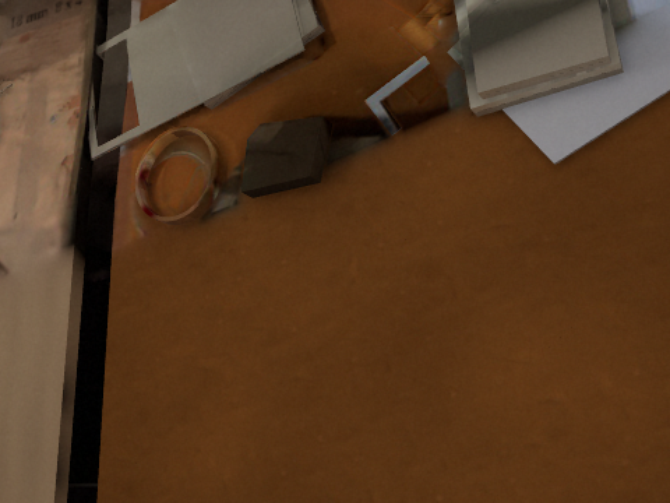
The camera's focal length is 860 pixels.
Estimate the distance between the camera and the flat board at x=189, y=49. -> 80.3 centimetres
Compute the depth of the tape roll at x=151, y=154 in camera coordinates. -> 80.0 centimetres
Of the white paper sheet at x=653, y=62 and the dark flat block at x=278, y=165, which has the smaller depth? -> the white paper sheet
